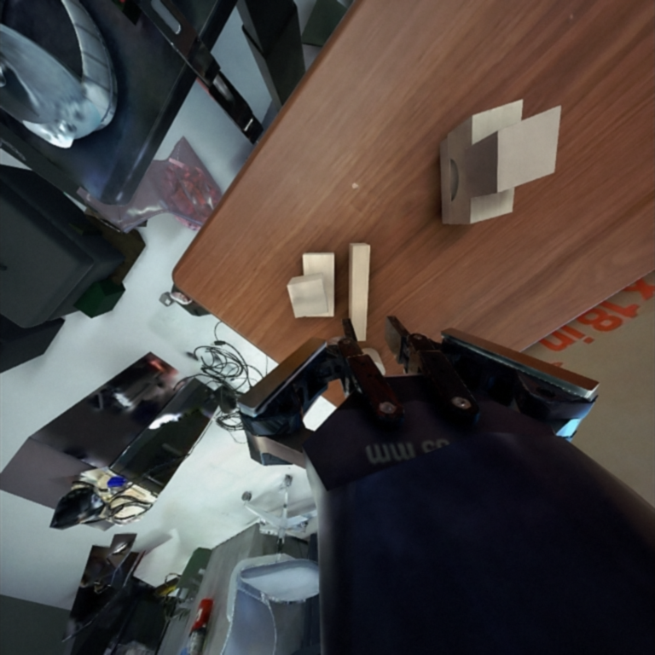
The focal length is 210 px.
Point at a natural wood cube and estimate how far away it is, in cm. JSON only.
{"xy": [530, 159], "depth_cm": 11.3}
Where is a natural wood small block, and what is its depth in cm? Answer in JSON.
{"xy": [303, 293], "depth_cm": 17.3}
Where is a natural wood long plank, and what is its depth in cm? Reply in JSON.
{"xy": [359, 311], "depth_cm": 19.7}
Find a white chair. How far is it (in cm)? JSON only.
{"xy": [290, 568], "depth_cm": 135.1}
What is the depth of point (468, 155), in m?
0.13
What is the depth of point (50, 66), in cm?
14.6
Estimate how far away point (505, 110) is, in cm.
12.6
